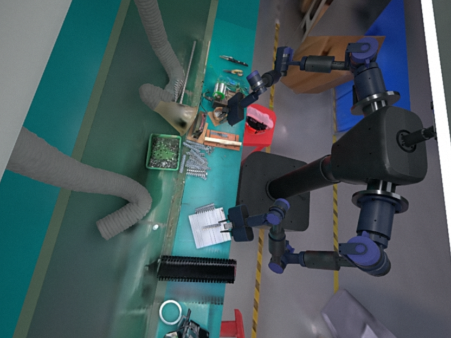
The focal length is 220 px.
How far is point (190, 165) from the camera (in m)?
1.246
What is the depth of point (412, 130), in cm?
83.8
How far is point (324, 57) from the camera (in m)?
1.109
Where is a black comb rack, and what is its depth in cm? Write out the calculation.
Position in the image: (204, 271)
Endpoints: (157, 267), (235, 270)
Size in pixels = sqrt((235 - 157)**2 + (270 - 267)**2) = 78 px
Actual size ~ 39.6 cm
Depth = focal length * actual size / size in pixels = 220 * 39.6 / 78 = 111.7 cm
